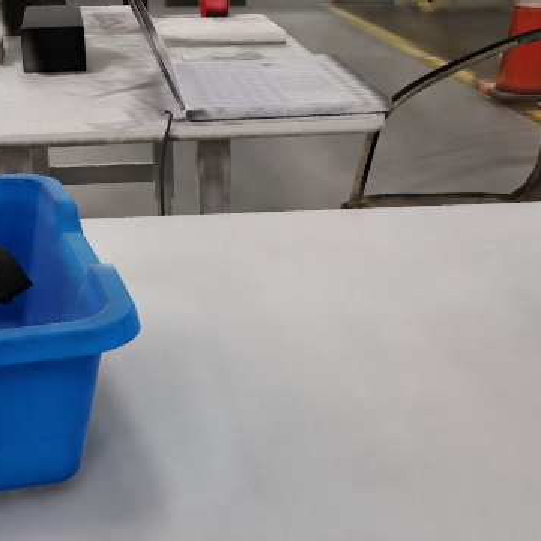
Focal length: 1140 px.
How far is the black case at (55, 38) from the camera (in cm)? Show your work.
Physical size: about 9.7 cm
Edges: (21, 40), (84, 37)
Size in pixels = sqrt((84 - 21)^2 + (40 - 37)^2) = 63 px
Depth = focal length * physical size / size in pixels = 1140 * 9.7 / 63 = 175.5 cm
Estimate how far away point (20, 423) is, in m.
0.440
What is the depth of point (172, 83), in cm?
137.6
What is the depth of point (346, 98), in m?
1.433
